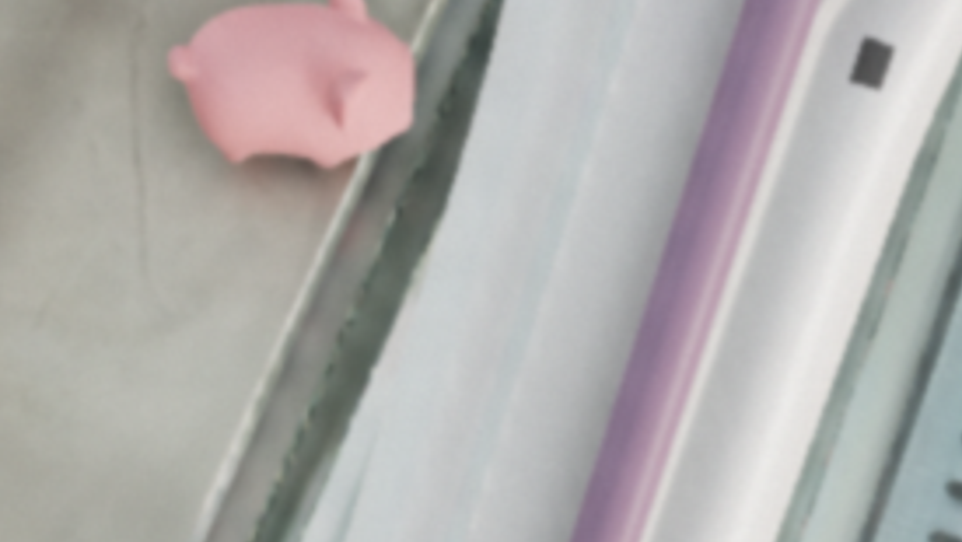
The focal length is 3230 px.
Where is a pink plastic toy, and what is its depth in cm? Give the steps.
Pixel: (288, 106)
Edge pixels: (199, 120), (398, 41)
Apparent size = √((398 − 199)² + (120 − 41)²) = 214 px
Real size ≈ 4.2 cm
Distance from the camera = focal length × real size / apparent size = 3230 × 4.2 / 214 = 63.4 cm
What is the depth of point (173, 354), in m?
0.63
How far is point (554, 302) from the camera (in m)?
0.36
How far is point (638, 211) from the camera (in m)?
0.35
